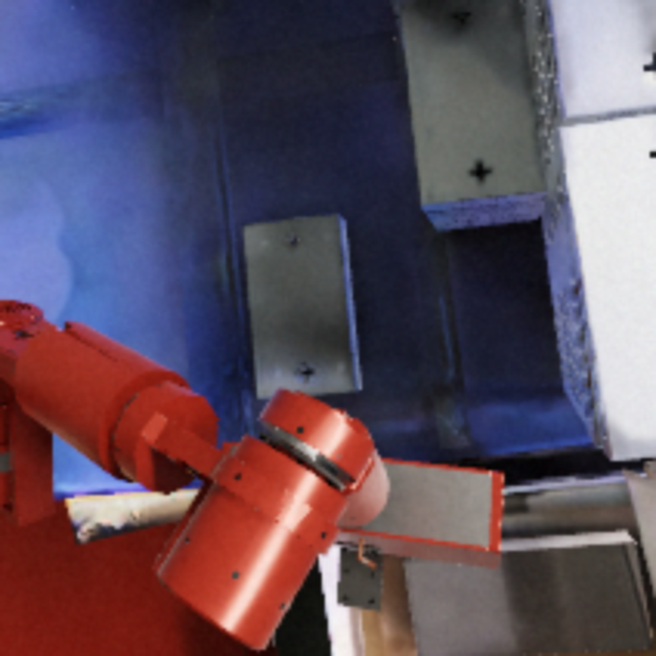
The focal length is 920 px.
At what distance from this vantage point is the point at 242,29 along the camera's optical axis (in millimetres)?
927

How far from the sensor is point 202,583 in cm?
37.8

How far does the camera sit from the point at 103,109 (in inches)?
37.33

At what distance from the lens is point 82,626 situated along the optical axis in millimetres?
1145

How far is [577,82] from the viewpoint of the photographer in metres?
0.468

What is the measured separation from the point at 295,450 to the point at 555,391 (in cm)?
53.6

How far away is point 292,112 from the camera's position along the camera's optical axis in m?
0.919

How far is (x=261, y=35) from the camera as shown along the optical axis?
0.924m

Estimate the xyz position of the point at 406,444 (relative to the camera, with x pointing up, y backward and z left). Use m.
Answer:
(-0.106, -0.903, -0.072)

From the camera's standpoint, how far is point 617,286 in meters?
0.464

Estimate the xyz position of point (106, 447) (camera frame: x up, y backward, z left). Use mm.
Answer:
(-57, -458, 110)

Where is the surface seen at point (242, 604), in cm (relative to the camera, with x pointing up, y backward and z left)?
(-10.7, -37.8, 3.5)

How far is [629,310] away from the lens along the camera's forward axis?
1.520 ft
